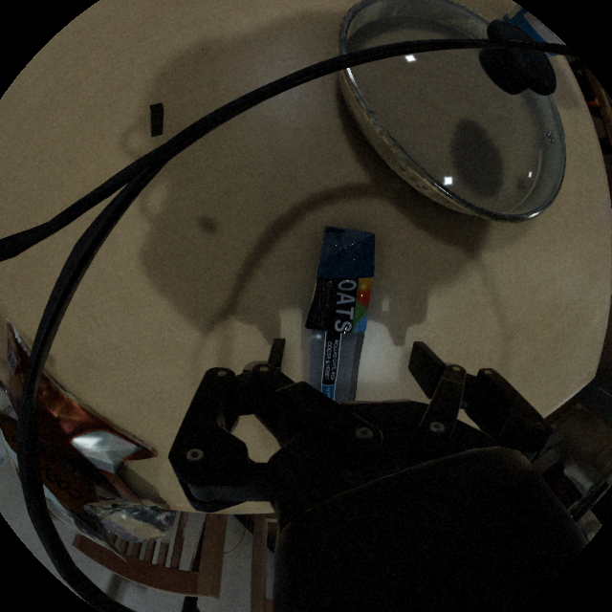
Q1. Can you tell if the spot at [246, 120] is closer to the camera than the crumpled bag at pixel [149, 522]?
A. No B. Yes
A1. B

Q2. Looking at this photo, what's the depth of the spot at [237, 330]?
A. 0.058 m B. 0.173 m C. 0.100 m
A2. B

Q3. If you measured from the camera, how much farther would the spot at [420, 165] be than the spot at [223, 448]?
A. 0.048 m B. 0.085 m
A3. A

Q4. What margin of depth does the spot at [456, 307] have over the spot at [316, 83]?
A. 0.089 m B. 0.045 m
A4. B

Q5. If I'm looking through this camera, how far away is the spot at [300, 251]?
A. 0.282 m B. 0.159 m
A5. B

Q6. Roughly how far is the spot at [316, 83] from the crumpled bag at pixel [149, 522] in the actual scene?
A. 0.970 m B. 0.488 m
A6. B

